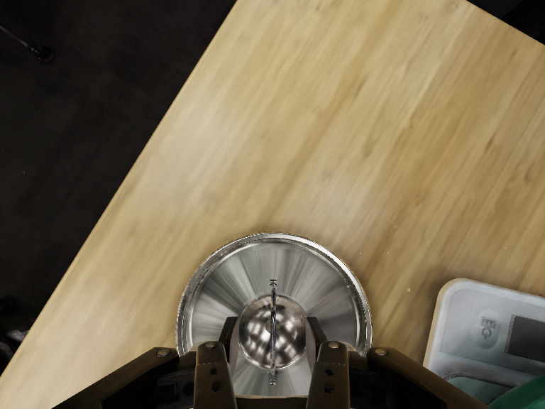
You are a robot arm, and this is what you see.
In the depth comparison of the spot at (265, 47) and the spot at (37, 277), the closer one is the spot at (265, 47).
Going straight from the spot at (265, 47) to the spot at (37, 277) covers 120 centimeters.
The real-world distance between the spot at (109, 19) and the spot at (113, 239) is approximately 120 centimeters.
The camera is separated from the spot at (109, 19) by 101 centimeters.
